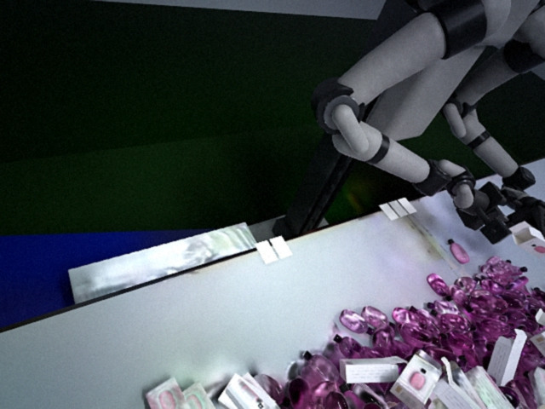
Looking at this photo, would you say the pink bottle at x=461, y=301 is nearer to the camera than point x=93, y=204?
[A] Yes
[B] No
A
Looking at this photo, would you say the white box at x=524, y=241 is nearer to the camera than point x=408, y=398?
[A] Yes
[B] No
B
Looking at this photo, would you say point x=233, y=187 is nearer to the camera than point x=283, y=240?
[A] Yes
[B] No
B
Looking at this photo, would you say point x=24, y=371 is nearer to the camera than point x=312, y=129?
[A] Yes
[B] No
A
Estimate the distance between the camera and point x=276, y=241.
[A] 81cm
[B] 138cm
A
I'd like to know the distance between point x=408, y=398 and the pink bottle at x=461, y=301.
[A] 55cm
[B] 37cm
[C] 25cm
[D] 16cm
B
